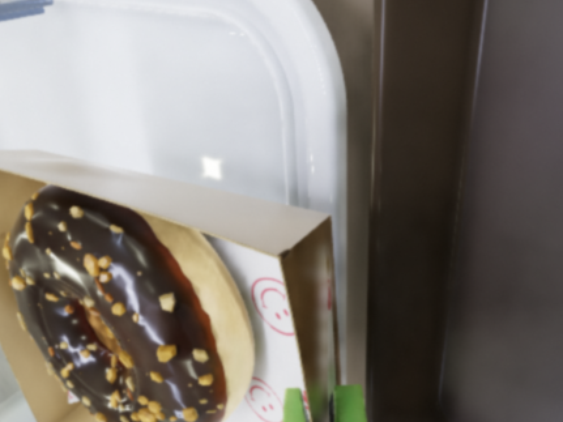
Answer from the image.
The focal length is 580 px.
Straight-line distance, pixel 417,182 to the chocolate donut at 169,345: 8.2cm.
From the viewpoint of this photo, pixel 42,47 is 28.9cm away.
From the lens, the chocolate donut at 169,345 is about 15.1cm away.
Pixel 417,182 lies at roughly 16.5cm from the camera.
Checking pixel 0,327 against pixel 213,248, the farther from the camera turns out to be pixel 0,327.
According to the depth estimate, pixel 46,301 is 18.3cm from the camera.
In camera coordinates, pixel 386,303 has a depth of 18.2cm.
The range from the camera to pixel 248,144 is 22.2cm.
